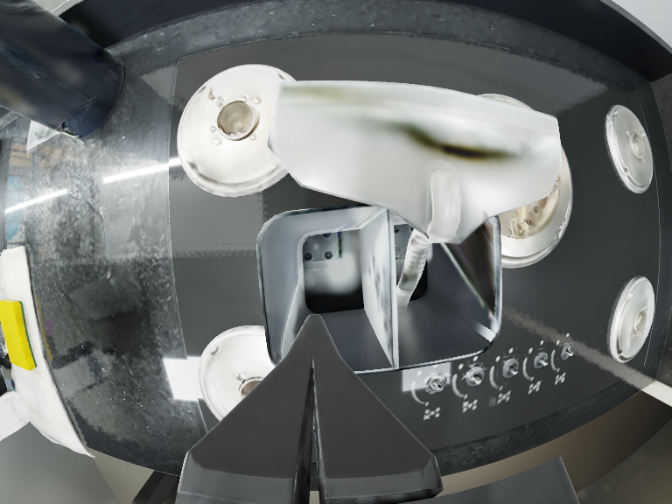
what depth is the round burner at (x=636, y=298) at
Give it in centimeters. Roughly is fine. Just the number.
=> 25
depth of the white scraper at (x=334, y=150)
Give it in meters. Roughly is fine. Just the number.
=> 0.12
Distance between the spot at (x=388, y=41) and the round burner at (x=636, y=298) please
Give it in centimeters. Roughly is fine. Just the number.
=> 46
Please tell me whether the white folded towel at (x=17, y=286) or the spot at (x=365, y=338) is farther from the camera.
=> white folded towel at (x=17, y=286)
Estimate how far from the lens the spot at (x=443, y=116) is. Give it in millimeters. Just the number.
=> 116
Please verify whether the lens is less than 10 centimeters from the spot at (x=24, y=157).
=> No.
